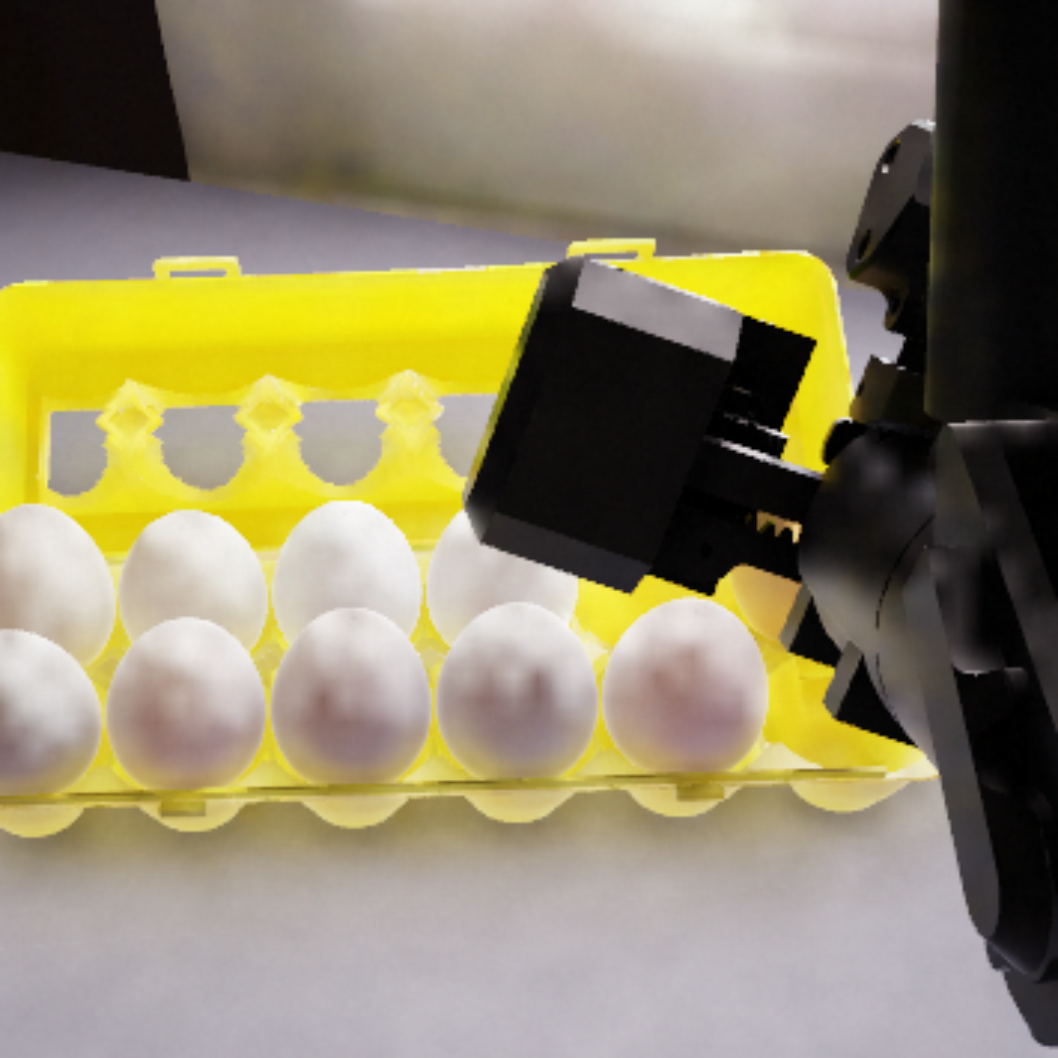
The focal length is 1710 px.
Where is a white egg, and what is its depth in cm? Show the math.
Position in the image: (7, 686)
Opposite edges: (6, 629), (30, 795)
Size in the image = sqrt((30 - 6)**2 + (795 - 629)**2) = 168 px
True size ~ 4.3 cm
Depth = focal length * true size / size in the image = 1710 * 4.3 / 168 = 43.8 cm
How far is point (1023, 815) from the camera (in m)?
0.19
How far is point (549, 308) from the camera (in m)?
0.34
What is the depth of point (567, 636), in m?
0.43
